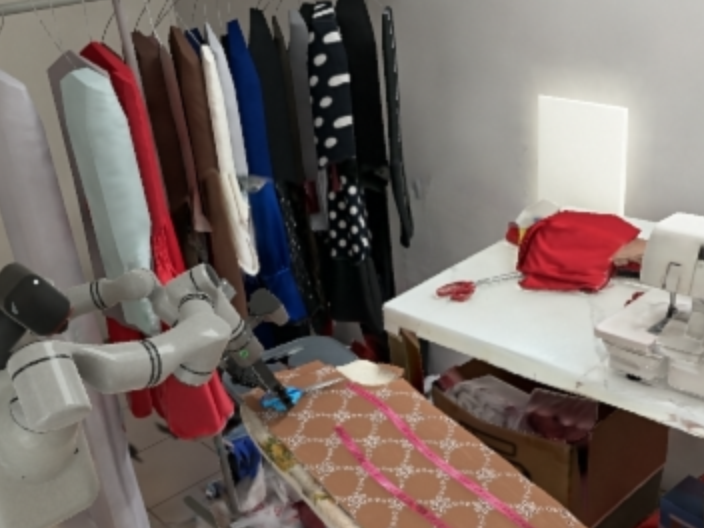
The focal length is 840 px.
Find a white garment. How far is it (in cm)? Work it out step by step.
Location: (213, 87)
Endpoints: (206, 46), (251, 273)
Span in pixels = √((251 - 206)² + (273 - 46)²) = 231 px
Physical span ≈ 55.6 cm
Depth = focal length × physical span / span in pixels = 840 × 55.6 / 231 = 202.2 cm
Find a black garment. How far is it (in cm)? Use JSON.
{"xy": [347, 285], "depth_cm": 251.6}
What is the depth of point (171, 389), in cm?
215.6
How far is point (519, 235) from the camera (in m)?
2.13
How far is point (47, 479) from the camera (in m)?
1.29
